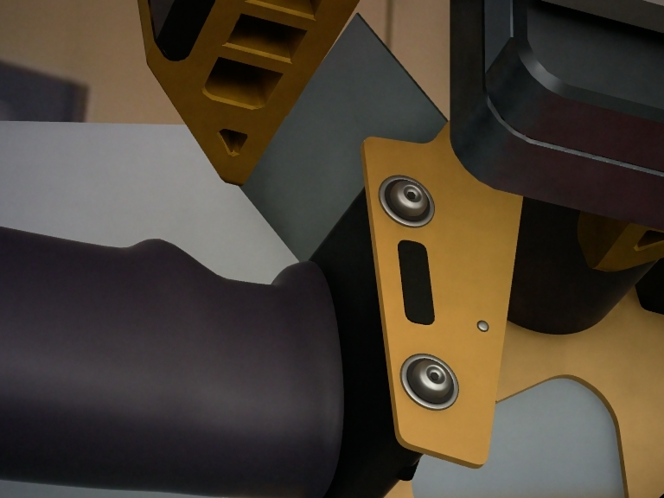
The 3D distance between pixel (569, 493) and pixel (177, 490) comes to 4.1 inches.
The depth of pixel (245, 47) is 16.5 inches.
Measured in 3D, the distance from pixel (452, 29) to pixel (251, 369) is 3.5 inches.
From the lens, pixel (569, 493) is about 20.2 inches away.
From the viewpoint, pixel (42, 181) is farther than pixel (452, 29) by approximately 5.4 inches.
